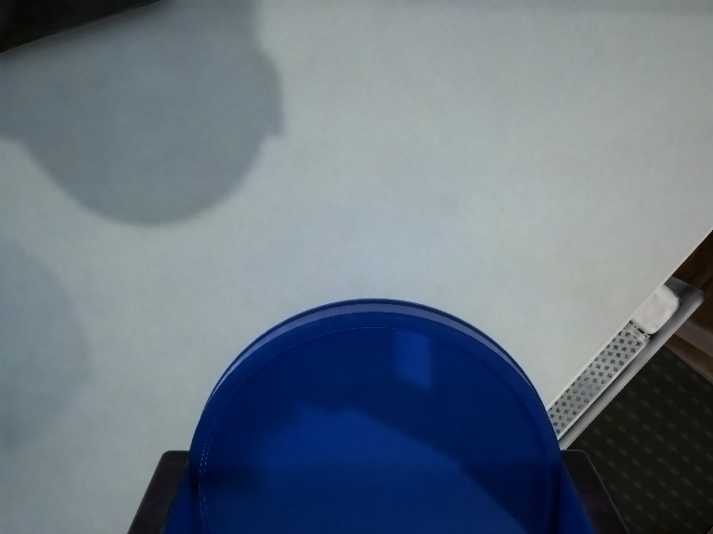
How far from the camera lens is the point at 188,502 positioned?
0.502ft

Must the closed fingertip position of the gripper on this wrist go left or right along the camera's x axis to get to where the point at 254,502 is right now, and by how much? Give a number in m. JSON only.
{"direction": "left", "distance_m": 0.025}

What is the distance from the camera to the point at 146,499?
141 millimetres

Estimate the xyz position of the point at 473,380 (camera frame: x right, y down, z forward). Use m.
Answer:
(0.023, 0.023, 0.151)

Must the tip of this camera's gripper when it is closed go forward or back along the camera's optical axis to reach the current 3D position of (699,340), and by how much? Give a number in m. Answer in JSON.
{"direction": "forward", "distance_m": 0.399}

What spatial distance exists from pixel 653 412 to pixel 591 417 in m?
0.732

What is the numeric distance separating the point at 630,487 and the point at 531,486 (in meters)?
1.090

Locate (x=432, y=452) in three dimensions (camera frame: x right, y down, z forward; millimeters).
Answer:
(15, 38, 154)

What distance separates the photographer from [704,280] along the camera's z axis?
0.510m

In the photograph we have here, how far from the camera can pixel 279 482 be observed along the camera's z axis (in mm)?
156

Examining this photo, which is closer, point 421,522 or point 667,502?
point 421,522

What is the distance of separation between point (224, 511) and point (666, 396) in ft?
3.527

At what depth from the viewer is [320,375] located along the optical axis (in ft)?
0.496

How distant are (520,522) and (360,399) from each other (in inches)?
1.69

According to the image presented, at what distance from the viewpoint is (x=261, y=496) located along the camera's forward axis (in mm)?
157

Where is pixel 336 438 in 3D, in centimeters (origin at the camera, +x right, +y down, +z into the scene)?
(-0.4, 3.5, 15.4)

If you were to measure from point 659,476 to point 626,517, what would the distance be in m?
0.081

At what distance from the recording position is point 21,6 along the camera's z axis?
0.227m

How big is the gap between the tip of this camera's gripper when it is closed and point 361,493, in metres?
0.015

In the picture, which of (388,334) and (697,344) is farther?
(697,344)

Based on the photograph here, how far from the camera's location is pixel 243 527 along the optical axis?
0.518 feet

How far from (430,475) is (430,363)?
24 millimetres

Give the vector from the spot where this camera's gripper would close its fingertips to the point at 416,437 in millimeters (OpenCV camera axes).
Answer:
(8, -11, -18)

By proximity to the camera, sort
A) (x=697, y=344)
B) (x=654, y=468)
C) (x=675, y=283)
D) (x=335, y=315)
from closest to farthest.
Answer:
(x=335, y=315)
(x=675, y=283)
(x=697, y=344)
(x=654, y=468)

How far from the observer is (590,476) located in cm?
14.8

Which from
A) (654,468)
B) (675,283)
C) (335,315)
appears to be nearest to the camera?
(335,315)

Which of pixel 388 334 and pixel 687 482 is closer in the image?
pixel 388 334
